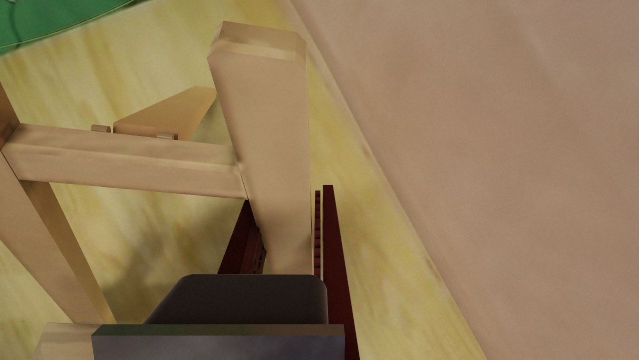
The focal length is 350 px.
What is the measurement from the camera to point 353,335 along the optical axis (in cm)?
8.4

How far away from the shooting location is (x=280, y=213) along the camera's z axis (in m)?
0.110

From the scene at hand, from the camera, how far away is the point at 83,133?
0.303 ft

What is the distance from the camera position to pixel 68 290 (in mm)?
169

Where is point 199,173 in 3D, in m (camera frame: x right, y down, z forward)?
(-0.032, -0.002, 0.093)

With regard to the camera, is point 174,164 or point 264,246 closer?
point 174,164

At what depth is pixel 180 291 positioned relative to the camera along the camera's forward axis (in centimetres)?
4.9

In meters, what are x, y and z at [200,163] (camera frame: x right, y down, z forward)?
(-0.032, -0.004, 0.093)

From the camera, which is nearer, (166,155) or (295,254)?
(166,155)

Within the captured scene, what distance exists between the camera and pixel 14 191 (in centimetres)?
10.0

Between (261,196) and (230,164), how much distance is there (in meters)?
0.013

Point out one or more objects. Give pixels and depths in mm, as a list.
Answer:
- light wooden easel stand [273,71]: 66 mm

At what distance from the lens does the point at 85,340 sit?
0.711 ft

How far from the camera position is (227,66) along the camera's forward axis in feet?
0.215

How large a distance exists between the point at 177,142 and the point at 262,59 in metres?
0.044

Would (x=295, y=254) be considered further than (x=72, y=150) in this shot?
Yes

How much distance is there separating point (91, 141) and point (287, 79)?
0.059 m

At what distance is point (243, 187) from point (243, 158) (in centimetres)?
1.4
